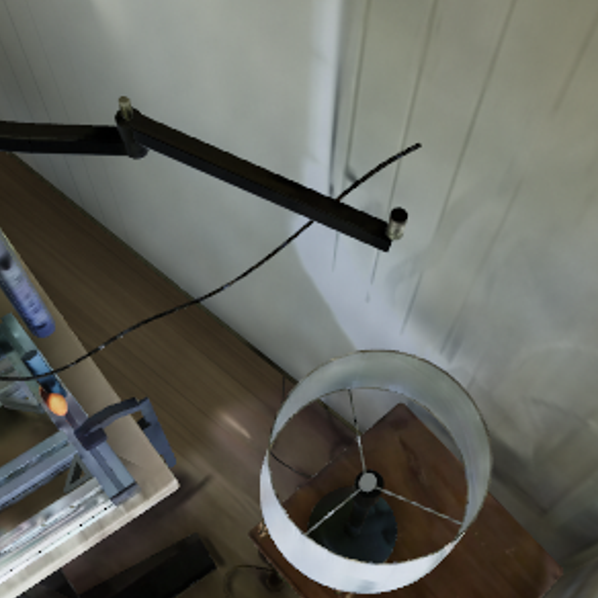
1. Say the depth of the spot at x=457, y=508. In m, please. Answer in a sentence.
Measured from the camera, the spot at x=457, y=508 is 1.3 m away.
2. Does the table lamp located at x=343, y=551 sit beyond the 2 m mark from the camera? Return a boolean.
False
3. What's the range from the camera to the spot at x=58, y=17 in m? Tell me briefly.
The depth at the spot at x=58, y=17 is 1.5 m.
